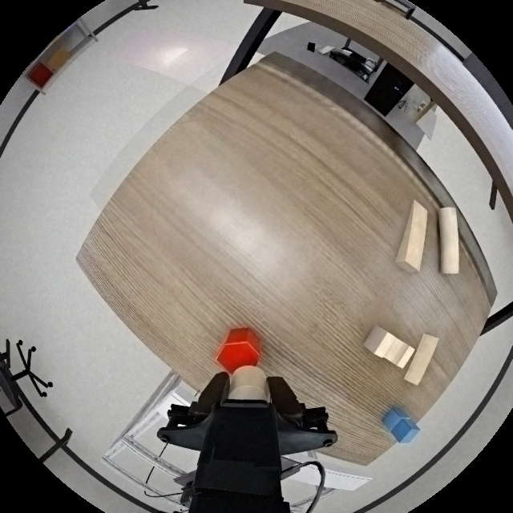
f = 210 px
Prompt: How far apart sideways are the gripper tips and the red hexagonal block located at (238, 344), and in what direction?
Response: 1.0 centimeters left

Prompt: sideways and vertical correction to aim the gripper at the wooden cylinder located at (447, 244)?
Response: 26.3 centimeters right, 11.6 centimeters up

Prompt: The gripper tips — how far from the blue cube located at (405, 430)?
Response: 26.2 centimeters

